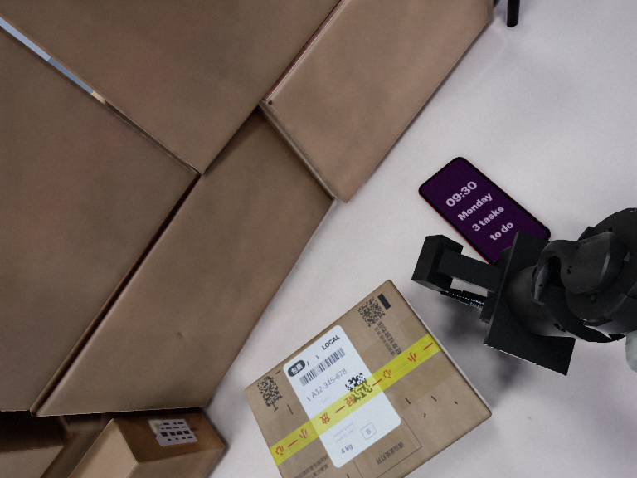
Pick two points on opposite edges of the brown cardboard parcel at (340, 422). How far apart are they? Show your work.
Actual size ≈ 19.8 cm
Edges: (278, 470), (442, 345)
Apparent size = √((442 - 278)² + (470 - 345)²) = 206 px
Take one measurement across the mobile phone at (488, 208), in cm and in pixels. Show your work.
Actual size ≈ 7.7 cm
Edges: (460, 237), (505, 192)
Apparent size = √((505 - 460)² + (237 - 192)²) = 64 px
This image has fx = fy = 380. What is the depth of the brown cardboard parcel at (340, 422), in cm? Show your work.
Distance from the camera = focal length × actual size / apparent size = 380 × 19.8 / 206 = 36.5 cm
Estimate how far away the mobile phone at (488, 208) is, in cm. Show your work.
Distance from the camera = focal length × actual size / apparent size = 380 × 7.7 / 64 = 45.7 cm
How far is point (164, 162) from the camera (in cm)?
32.5
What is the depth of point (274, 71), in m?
0.35
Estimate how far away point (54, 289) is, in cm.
30.3
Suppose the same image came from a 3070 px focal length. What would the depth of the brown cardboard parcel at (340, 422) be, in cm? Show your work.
Distance from the camera = focal length × actual size / apparent size = 3070 × 19.8 / 206 = 295.1 cm
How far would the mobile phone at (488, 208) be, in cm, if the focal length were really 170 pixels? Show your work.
Distance from the camera = focal length × actual size / apparent size = 170 × 7.7 / 64 = 20.5 cm
